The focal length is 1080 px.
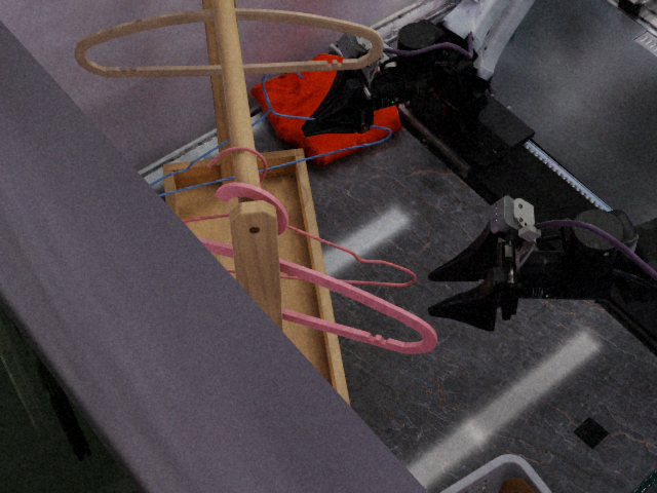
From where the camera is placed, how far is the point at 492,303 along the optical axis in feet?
4.18

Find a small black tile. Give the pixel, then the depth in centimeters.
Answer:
(592, 433), 155.9 centimeters

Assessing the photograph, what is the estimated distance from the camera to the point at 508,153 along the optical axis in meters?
1.85

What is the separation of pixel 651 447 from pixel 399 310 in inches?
23.19

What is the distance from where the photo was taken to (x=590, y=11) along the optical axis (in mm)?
2085

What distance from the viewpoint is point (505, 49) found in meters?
2.02

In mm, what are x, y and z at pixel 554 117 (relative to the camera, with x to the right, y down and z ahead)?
(403, -230, 1923)

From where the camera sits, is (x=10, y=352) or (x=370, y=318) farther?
(x=10, y=352)

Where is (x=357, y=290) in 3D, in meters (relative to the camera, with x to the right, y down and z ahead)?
(0.031, 0.047, 1.160)

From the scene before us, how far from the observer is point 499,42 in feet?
5.76

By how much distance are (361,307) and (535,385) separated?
0.29m

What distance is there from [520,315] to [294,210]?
413 millimetres

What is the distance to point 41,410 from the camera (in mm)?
2337

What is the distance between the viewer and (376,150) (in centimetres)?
188.4

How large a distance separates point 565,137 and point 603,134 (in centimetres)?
6.8

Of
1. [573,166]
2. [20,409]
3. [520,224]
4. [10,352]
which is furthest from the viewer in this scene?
[20,409]

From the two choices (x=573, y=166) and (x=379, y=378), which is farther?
(x=573, y=166)

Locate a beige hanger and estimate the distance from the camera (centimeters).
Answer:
(351, 65), 147.8 centimeters

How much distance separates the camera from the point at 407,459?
1.54m

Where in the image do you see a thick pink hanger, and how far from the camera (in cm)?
[426,345], 119.3 cm
